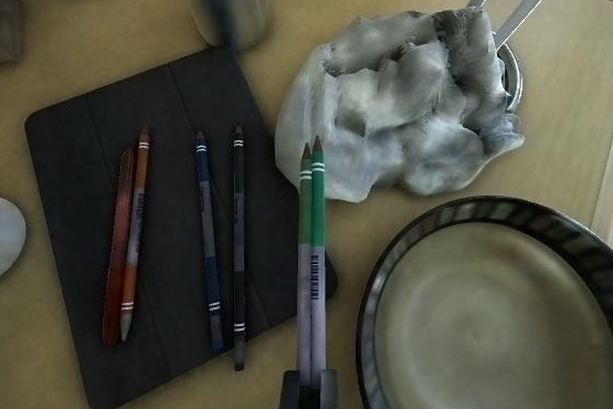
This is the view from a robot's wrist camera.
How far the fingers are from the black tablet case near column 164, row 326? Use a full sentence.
The distance separating the black tablet case near column 164, row 326 from the fingertips is 14.7 centimeters.

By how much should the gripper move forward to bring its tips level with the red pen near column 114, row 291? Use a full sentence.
In the pointing direction, the distance still to close between the jaws and the red pen near column 114, row 291 is 9.2 centimeters.

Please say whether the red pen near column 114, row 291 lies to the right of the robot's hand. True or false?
False.

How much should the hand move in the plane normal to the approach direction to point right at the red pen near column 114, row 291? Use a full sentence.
In the gripper's frame, pointing the fingers straight at the red pen near column 114, row 291 calls for a shift of 14.5 centimeters left and 1.1 centimeters up.

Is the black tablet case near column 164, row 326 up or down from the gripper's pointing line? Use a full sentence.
For pointing at the black tablet case near column 164, row 326, the required vertical shift in gripper coordinates is down.

